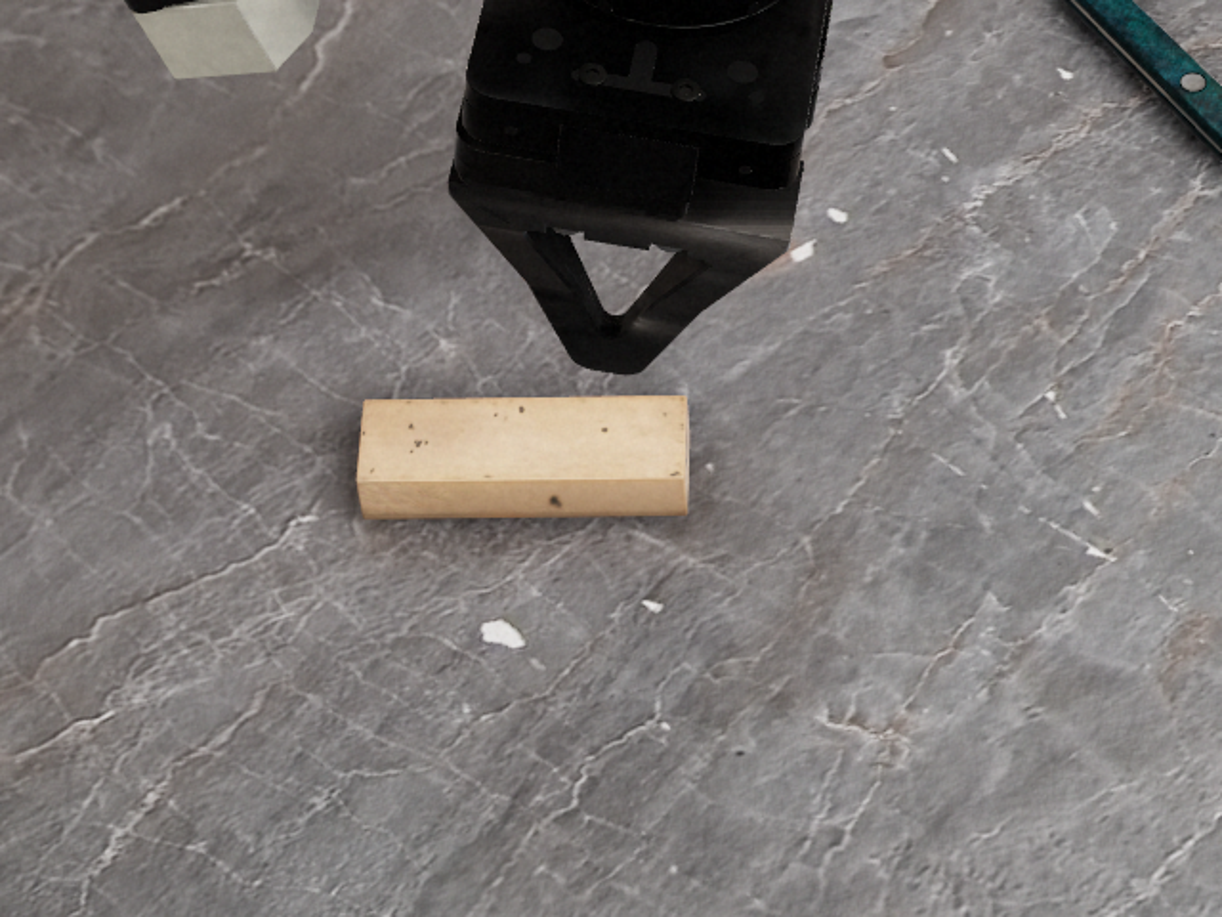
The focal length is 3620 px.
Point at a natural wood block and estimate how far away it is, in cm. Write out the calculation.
Position in the image: (558, 474)
Edge pixels: (359, 459), (689, 455)
Size in the image = √((689 − 359)² + (459 − 455)²) = 330 px
Physical size ≈ 7.5 cm
Distance = focal length × physical size / size in the image = 3620 × 7.5 / 330 = 82.3 cm
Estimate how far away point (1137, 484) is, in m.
0.828
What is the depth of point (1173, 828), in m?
0.771
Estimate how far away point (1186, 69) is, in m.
0.894
